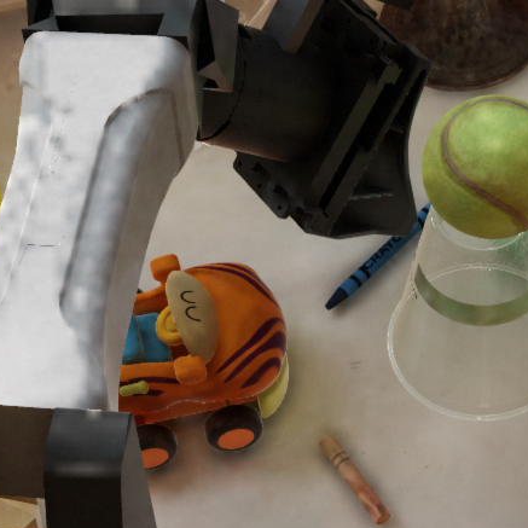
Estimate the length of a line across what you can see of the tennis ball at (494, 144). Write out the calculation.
True span: about 6.4 cm
Edges: (494, 94), (494, 238)
Span in pixels = 238 - 94 = 144 px
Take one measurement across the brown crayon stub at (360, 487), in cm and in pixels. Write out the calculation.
True span: about 5.4 cm
Edges: (323, 435), (385, 521)
Span in pixels = sqrt((385 - 323)^2 + (521 - 435)^2) = 106 px
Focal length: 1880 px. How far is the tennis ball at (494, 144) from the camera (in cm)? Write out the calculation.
Distance from the camera = focal length * true span / span in pixels = 1880 * 6.4 / 144 = 83.6 cm
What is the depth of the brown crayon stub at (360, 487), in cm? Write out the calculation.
Distance from the camera = focal length * true span / span in pixels = 1880 * 5.4 / 106 = 95.8 cm
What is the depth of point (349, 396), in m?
0.95
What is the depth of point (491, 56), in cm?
105.0
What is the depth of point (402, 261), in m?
0.99
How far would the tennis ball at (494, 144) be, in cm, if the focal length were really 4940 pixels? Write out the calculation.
Distance from the camera = focal length * true span / span in pixels = 4940 * 6.4 / 144 = 219.6 cm
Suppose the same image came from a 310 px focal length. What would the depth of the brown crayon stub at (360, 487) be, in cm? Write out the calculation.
Distance from the camera = focal length * true span / span in pixels = 310 * 5.4 / 106 = 15.8 cm
